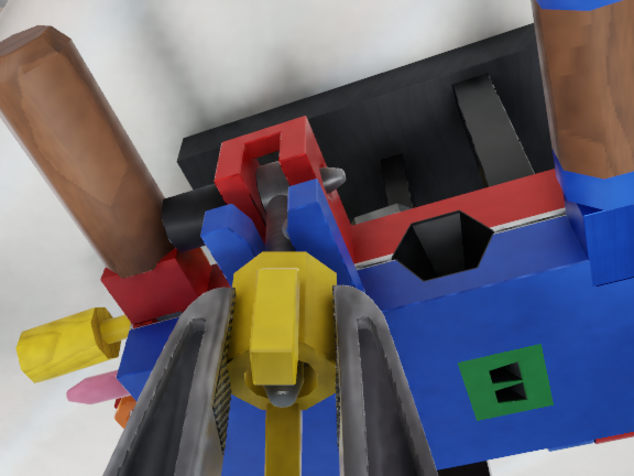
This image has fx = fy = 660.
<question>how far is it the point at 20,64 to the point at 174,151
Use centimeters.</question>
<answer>roughly 12.8 cm</answer>
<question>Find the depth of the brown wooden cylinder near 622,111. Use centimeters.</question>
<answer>Depth: 11.0 cm.</answer>
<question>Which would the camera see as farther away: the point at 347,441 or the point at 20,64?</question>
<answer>The point at 20,64, by depth.</answer>
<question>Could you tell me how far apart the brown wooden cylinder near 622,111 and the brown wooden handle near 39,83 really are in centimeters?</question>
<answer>10.6 cm or so.</answer>
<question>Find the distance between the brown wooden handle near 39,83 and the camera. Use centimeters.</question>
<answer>The camera is 12.7 cm from the brown wooden handle near 39,83.</answer>
